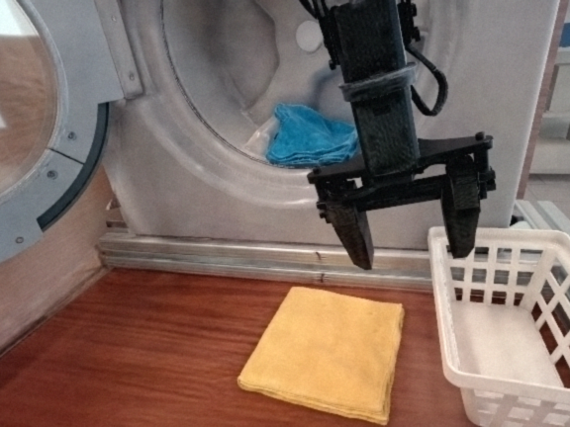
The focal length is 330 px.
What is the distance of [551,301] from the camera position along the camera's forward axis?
230mm

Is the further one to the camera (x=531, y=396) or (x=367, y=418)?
(x=367, y=418)

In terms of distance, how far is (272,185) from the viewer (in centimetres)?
33.5

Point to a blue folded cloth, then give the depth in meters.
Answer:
[338,138], 0.359 meters

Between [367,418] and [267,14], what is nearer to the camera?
[367,418]

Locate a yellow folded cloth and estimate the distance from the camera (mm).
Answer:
[306, 333], 264 mm

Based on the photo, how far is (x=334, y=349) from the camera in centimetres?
24.4

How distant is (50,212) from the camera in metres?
0.273

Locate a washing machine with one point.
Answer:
[160, 189]

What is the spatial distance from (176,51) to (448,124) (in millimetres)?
252

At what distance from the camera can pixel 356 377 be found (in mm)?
219

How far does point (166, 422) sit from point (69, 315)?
0.169 metres

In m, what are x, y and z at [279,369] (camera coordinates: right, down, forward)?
(-0.003, 0.109, 0.236)

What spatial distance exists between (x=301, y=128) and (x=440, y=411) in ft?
0.848

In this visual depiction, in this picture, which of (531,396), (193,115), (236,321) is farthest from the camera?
(193,115)

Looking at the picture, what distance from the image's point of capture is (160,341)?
0.287 m

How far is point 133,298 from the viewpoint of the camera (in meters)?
0.343

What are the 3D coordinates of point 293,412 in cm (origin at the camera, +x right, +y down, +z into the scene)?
(0.6, 12.8, 21.5)

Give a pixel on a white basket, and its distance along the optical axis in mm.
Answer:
[519,378], 209 mm

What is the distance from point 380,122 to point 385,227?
0.479 ft

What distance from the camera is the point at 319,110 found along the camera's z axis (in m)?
0.382
